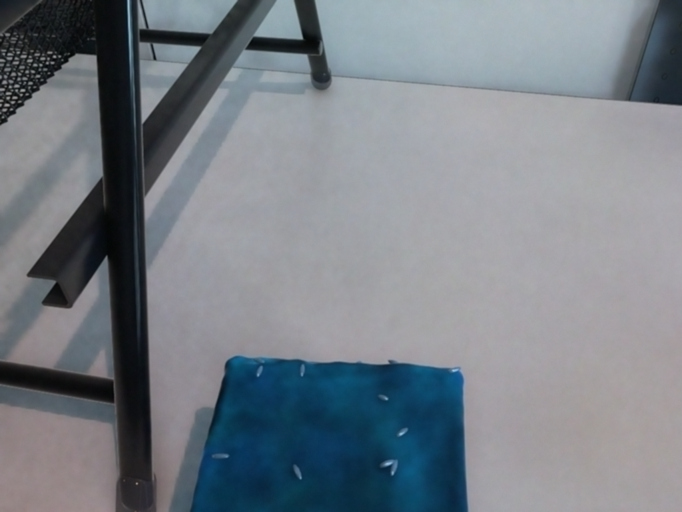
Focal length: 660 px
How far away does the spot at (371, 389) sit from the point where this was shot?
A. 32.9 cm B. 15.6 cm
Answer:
B. 15.6 cm
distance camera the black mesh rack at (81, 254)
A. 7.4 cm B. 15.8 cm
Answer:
B. 15.8 cm
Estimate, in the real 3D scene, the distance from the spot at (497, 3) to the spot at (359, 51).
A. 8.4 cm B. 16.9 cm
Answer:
A. 8.4 cm
